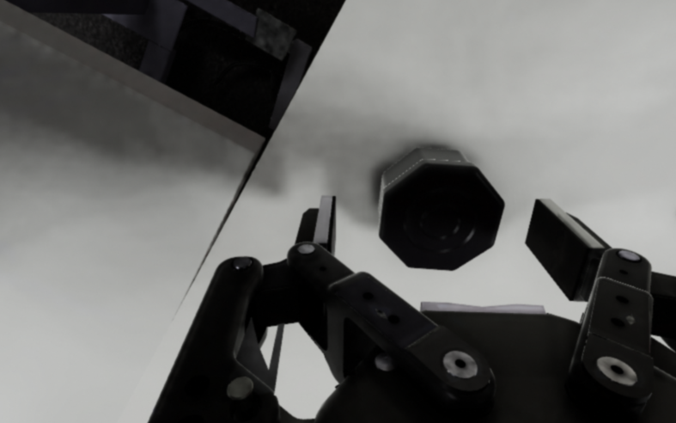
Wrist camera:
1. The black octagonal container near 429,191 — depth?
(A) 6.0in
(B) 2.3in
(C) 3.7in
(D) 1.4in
A
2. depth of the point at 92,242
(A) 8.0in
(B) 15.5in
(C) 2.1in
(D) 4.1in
A
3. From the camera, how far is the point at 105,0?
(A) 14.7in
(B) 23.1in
B
